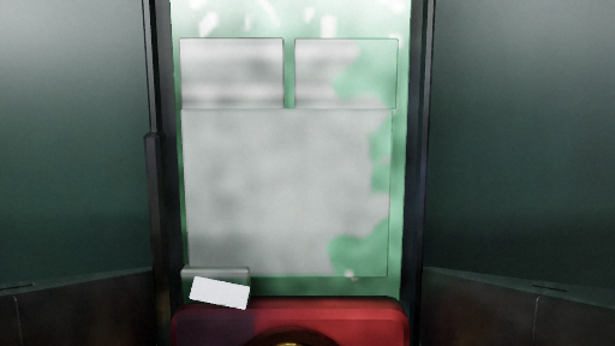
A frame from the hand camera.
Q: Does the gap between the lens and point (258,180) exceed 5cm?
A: yep
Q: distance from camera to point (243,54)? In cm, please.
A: 9.6
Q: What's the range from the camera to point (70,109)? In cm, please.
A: 14.4
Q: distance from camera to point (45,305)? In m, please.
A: 0.070
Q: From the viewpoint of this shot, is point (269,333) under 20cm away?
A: yep
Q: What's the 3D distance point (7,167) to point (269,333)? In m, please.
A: 0.096
